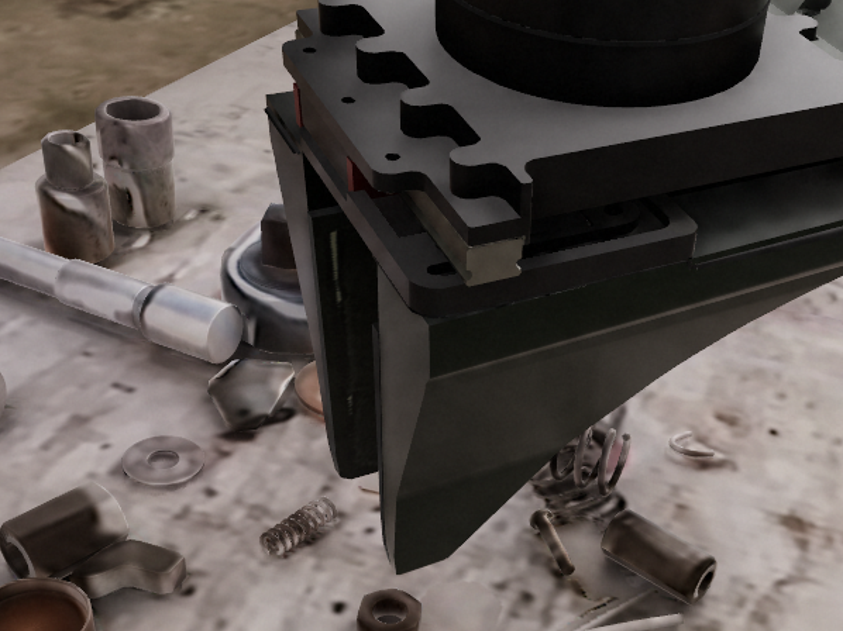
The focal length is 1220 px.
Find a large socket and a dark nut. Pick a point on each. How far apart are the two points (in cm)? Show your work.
Large socket: at (141, 141), depth ≈ 38.8 cm
Dark nut: at (412, 607), depth ≈ 28.2 cm
Offset across the image ≈ 17.1 cm
Depth offset = 38.8 - 28.2 = 10.6 cm
Distance = √(offset across the image² + depth offset²) = √(17.1² + 10.6²) = 20.1 cm
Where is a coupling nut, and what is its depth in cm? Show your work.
Position in the image: (619, 540)
Opposite edges: (607, 526), (710, 585)
Size in pixels = √((710 - 607)² + (585 - 526)²) = 119 px
Physical size ≈ 3.0 cm
Depth = focal length · physical size / size in pixels = 1220 · 3.0 / 119 = 30.8 cm
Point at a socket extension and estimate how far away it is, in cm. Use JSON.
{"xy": [200, 321], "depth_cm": 34.2}
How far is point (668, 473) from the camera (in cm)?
34.6
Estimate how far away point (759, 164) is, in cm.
20.1
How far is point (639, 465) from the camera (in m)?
0.35
